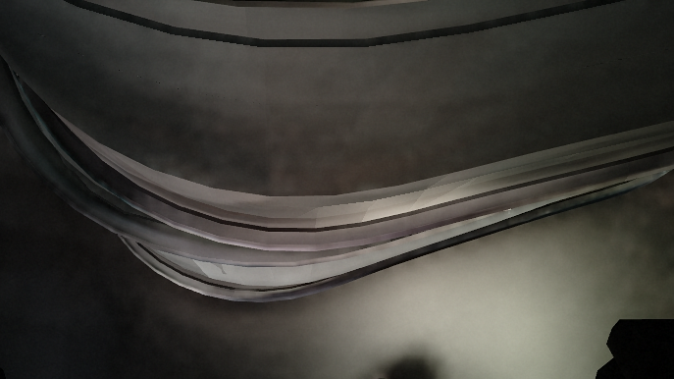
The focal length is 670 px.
Which direction, left or right, aligns the end effector with pixel (99, 278)?
Answer:
left
Which direction, left or right, aligns the end effector with pixel (147, 363)?
Answer:
left
What is the forward (approach-axis) distance from the jaw tips to pixel (147, 363)?
Answer:
about 50 millimetres
